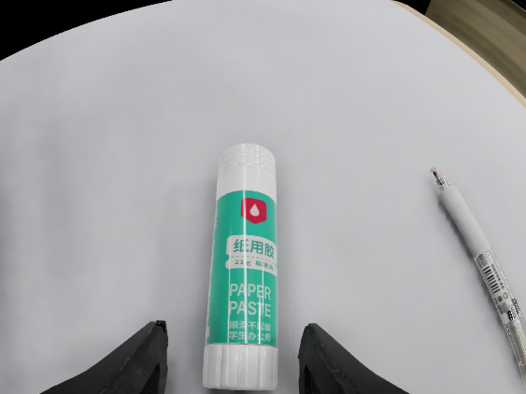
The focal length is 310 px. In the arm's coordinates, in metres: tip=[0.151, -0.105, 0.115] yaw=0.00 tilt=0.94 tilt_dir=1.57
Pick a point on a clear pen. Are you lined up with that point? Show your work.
Clear pen: pixel (481, 243)
Spot straight below the gripper: (233, 345)
Offset right in the image ~ 0.123 m
Offset up in the image ~ 0.039 m
Image right, in the arm's axes = (cos(yaw), sin(yaw)) = (cos(0.00), sin(0.00)) = (1.000, 0.000)
Image up, in the arm's axes = (-sin(yaw), cos(yaw)) = (0.000, 1.000)
Move = offset right * image right + offset up * image up = 0.123 * (1.000, 0.000) + 0.039 * (0.000, 1.000) = (0.123, 0.039) m
Target = tip + move = (0.151, -0.105) + (0.123, 0.039) = (0.274, -0.066) m
Distance to move = sqrt(0.123**2 + 0.039**2) = 0.129 m
Lined up (within 0.02 m)? 0.129 >= 0.02, so no
